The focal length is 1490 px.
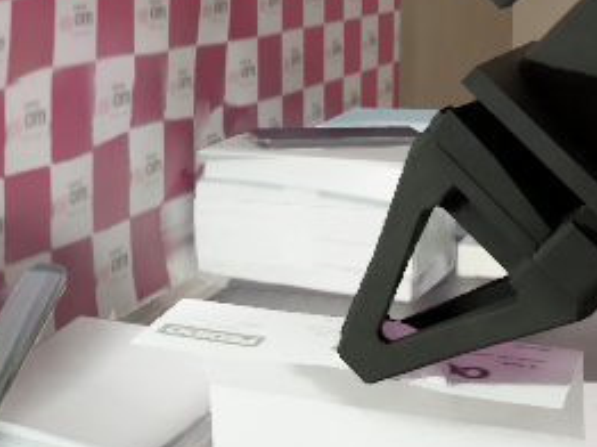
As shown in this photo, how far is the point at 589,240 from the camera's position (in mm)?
393

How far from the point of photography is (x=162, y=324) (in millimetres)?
500

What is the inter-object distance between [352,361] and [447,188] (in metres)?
0.069

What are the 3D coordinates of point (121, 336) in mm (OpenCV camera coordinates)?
(-118, 75, 998)

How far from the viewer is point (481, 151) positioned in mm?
414

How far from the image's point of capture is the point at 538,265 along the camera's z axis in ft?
1.360

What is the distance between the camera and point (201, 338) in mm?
489

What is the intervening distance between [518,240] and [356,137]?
0.932 m

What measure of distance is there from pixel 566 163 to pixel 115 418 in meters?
0.521

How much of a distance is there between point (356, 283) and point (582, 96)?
90.2 cm

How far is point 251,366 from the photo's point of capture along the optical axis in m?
0.548

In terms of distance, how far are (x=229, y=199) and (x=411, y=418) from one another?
792mm

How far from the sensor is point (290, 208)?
1.309 m

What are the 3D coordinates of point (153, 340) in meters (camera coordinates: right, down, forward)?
(-0.047, 0.038, 0.485)

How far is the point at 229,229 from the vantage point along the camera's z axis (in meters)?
1.329

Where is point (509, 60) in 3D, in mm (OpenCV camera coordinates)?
(59, -46, 424)

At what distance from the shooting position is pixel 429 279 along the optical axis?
1333 millimetres
